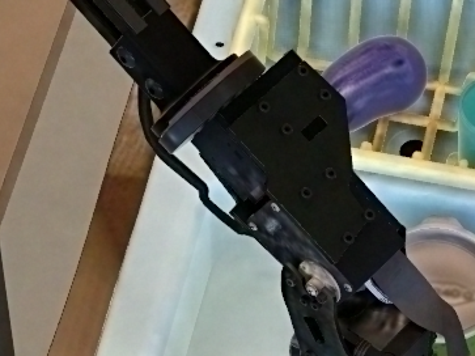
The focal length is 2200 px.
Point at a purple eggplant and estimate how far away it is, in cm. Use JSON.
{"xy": [374, 85], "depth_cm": 106.9}
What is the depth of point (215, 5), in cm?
107.7
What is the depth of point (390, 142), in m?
1.10
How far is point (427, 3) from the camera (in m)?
1.10
